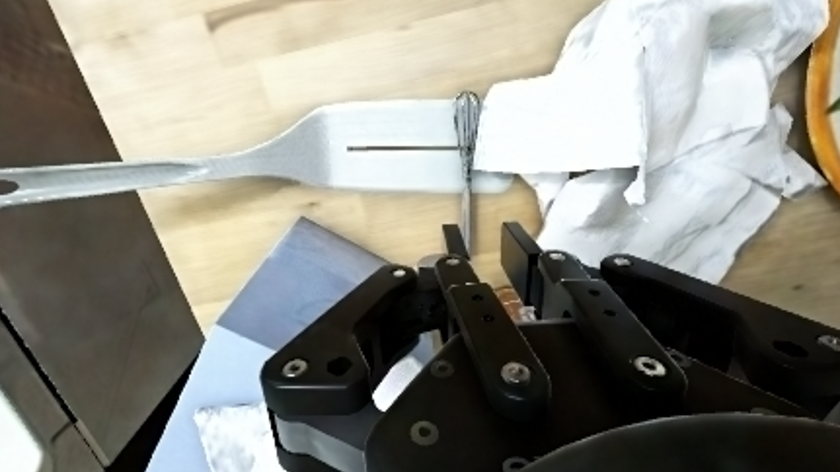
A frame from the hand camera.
Q: fingertip offset to the crumpled white cloth at (634, 114) in gripper frame?
A: 0.081 metres to the left; 0.054 metres up; 0.035 metres forward
B: 0.081 metres to the right; 0.054 metres down; 0.035 metres forward
C: 0.081 metres to the right; 0.054 metres up; 0.035 metres forward
D: 0.081 metres to the left; 0.054 metres down; 0.035 metres forward
C: 0.081 metres to the right; 0.054 metres up; 0.035 metres forward
How far forward must the end effector still travel before its fingertips draw level with the small whisk at (464, 225)?
A: 0.063 metres
B: 0.096 metres
C: 0.041 metres
D: 0.148 metres
B: 0.096 metres
What's the distance between the gripper's fingertips and the slotted kitchen utensil at (310, 141)?
A: 0.506 metres
B: 0.268 metres
C: 0.142 metres
D: 0.955 metres
C: 0.142 metres
Identify whether the spot at (757, 258) is left or right of the gripper in the image.
A: right
B: left
A: right
How far past the fingertips, in the pointing direction, is the spot at (757, 258)?
A: 0.098 metres
B: 0.055 metres
A: 0.098 metres
